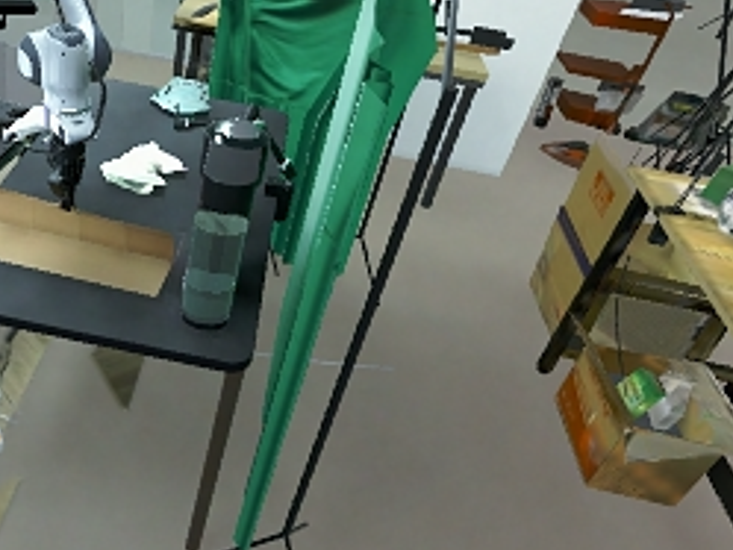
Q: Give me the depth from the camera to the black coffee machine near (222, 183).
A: About 1.32 m.
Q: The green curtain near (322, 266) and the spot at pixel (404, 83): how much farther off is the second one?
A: About 1.22 m.
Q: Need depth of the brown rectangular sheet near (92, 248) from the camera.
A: About 1.53 m.
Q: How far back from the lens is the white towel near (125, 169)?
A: About 1.82 m.
